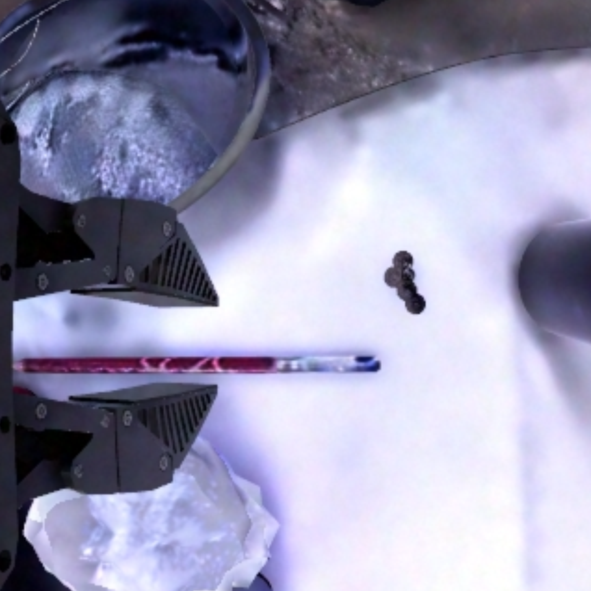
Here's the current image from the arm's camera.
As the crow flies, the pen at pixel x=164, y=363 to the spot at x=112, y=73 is 15.0 centimetres.
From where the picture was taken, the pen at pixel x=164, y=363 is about 25.6 centimetres away.
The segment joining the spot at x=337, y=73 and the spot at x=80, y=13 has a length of 14.7 centimetres.
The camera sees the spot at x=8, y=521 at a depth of 7.4 centimetres.
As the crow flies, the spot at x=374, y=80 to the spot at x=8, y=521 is 24.5 centimetres.
